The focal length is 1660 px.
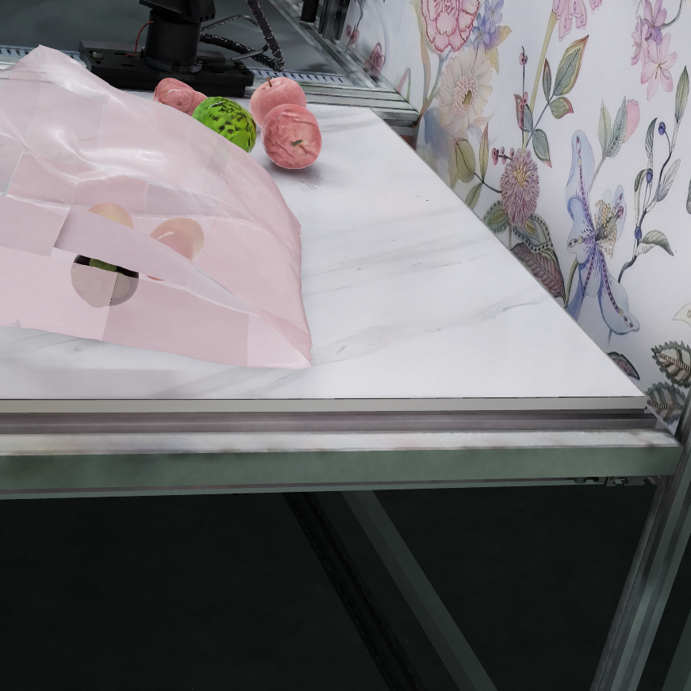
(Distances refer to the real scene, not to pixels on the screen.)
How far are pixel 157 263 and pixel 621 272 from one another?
20.03 inches

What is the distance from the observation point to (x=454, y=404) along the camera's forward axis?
4.631 feet

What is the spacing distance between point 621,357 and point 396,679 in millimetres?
610

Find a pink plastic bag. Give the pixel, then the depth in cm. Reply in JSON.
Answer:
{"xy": [209, 231], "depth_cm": 135.2}

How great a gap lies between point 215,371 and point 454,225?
476mm

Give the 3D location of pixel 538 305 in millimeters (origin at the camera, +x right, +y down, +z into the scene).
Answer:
(188, -40, 1619)

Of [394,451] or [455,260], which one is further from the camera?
[455,260]

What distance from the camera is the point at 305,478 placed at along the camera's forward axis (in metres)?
1.335

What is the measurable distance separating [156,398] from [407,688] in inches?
32.89

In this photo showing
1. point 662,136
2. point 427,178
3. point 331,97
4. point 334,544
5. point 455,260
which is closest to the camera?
point 662,136

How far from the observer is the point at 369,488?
4.638ft

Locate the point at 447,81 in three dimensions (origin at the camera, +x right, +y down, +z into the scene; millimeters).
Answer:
(124, -321, 2013)

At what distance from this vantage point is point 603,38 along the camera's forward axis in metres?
1.678

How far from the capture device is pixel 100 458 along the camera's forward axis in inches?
49.57

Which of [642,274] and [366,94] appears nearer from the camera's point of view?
[642,274]

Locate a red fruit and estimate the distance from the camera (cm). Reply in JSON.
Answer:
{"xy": [293, 145], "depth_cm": 177.8}

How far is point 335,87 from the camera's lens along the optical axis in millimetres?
2108

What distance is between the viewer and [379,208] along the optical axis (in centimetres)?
176.1

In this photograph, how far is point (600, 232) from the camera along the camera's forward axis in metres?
1.674
